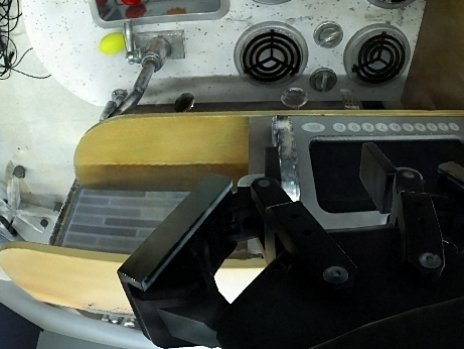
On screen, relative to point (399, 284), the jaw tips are higher.
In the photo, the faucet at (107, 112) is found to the left of the gripper.
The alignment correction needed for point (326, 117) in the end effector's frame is 41 millimetres to the right and 39 millimetres down.
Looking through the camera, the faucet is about 462 millimetres away.
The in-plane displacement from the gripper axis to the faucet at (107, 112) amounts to 272 millimetres to the left and 65 millimetres down.
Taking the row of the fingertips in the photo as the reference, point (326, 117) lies above it.
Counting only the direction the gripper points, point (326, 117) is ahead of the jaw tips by 181 millimetres.
